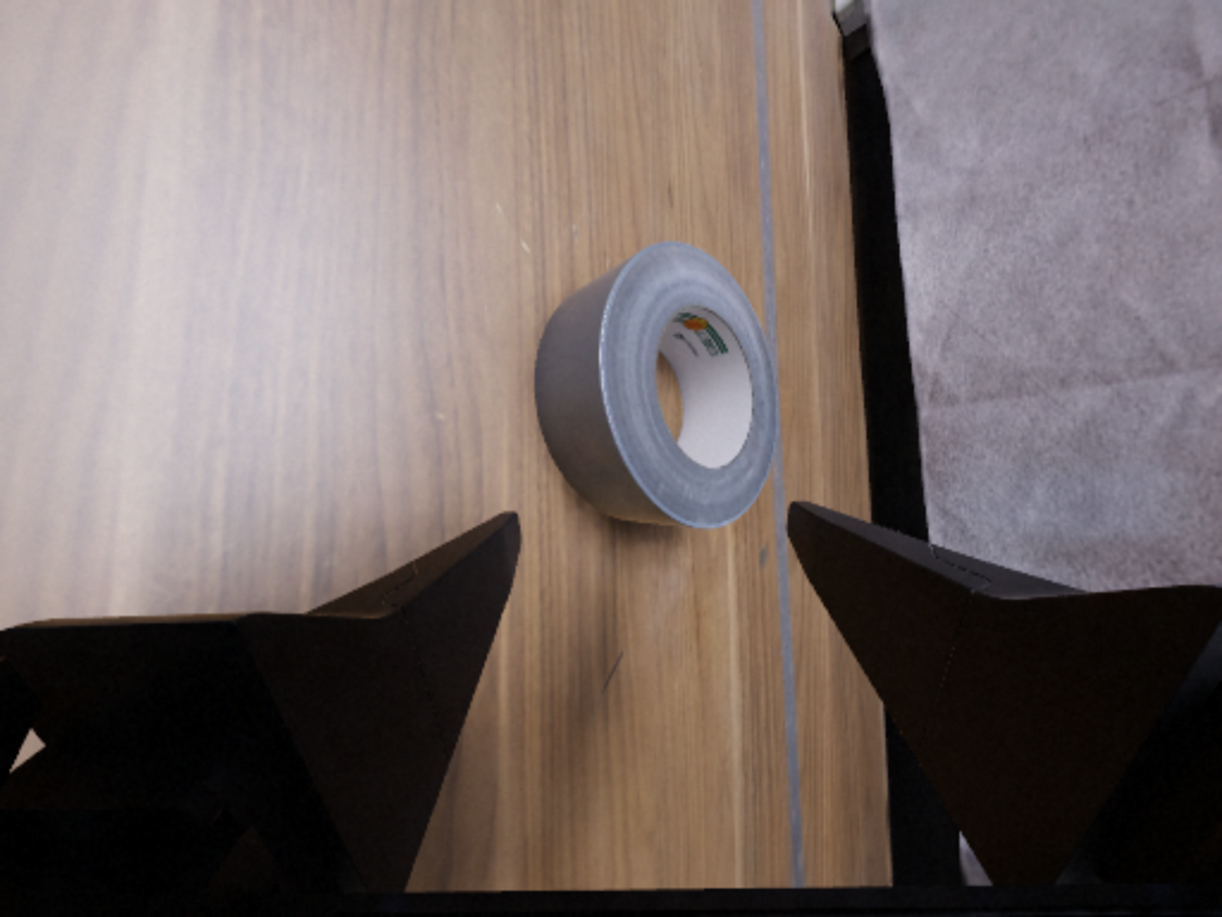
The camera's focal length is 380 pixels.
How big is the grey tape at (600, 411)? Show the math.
True size ≈ 12.3 cm
Edge pixels: (656, 243), (656, 522)
Size in pixels = 522 - 243 = 279 px
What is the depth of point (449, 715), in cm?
7.3
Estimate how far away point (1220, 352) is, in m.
0.29
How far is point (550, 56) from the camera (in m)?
0.20
